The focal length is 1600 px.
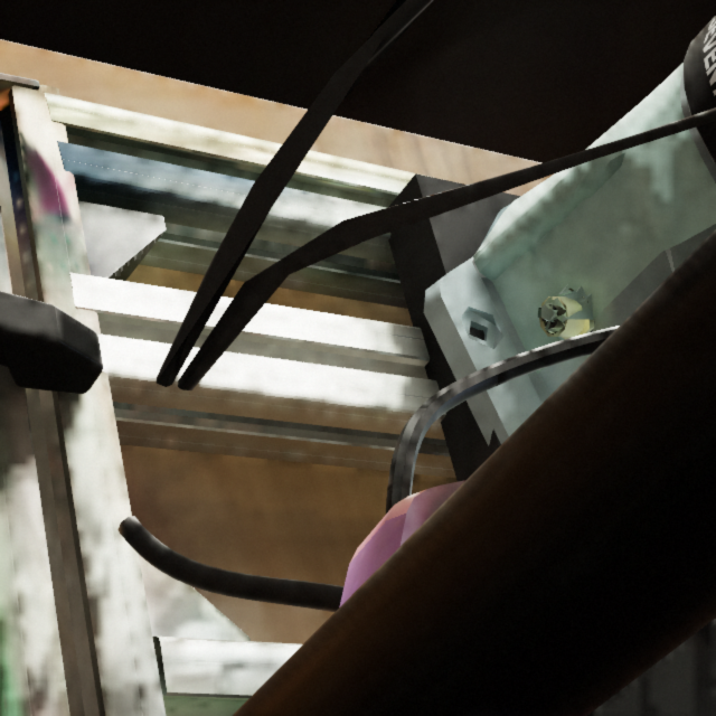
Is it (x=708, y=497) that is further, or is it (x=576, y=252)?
(x=576, y=252)

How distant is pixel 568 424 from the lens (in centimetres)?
16.6

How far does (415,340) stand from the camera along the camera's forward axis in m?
0.561

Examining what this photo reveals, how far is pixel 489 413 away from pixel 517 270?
5.4cm

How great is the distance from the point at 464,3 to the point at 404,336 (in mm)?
846

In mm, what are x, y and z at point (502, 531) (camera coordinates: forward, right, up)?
(173, 16, -19)

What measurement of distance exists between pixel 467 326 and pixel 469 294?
0.042ft

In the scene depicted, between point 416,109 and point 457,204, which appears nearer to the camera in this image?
point 457,204

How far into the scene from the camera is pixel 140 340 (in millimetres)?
495

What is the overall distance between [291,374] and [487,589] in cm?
34.7

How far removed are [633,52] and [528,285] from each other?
3.326 feet

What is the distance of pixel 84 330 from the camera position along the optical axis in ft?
1.516

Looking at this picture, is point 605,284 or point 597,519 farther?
point 605,284

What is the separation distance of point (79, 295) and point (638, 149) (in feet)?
0.591

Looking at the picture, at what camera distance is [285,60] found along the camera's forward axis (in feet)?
4.411

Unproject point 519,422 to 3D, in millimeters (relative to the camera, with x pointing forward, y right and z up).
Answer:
(525, 53, -21)

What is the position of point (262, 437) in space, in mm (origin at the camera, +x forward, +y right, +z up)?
(532, -32, -27)

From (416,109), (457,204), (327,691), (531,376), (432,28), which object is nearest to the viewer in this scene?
(327,691)

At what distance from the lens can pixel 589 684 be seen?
0.589ft

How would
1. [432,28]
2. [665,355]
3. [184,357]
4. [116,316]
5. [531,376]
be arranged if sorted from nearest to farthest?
1. [665,355]
2. [184,357]
3. [116,316]
4. [531,376]
5. [432,28]

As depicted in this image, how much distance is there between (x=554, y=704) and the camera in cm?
18.3

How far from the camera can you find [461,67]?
1427 millimetres

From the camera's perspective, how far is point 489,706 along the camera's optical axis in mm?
183
